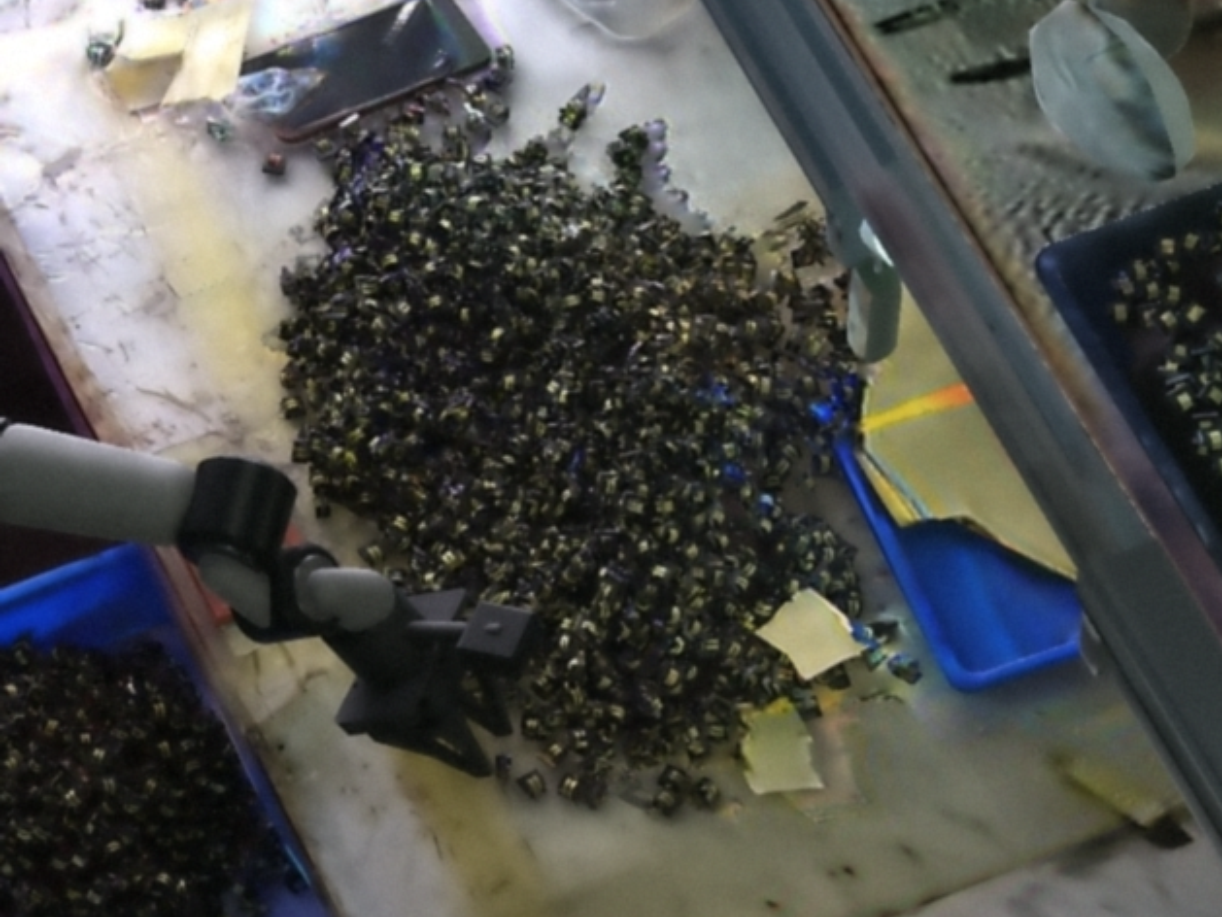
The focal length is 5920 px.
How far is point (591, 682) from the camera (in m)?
3.786
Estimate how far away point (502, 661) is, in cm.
362.9
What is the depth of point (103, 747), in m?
3.981
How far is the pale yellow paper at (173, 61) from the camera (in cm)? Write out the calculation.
True span ≈ 9.9 cm
Edges: (110, 78), (244, 43)
Span in pixels = sqrt((244 - 110)^2 + (78 - 43)^2) = 138 px
Distance from the camera = focal length * true span / span in pixels = 5920 * 9.9 / 138 = 424.7 cm
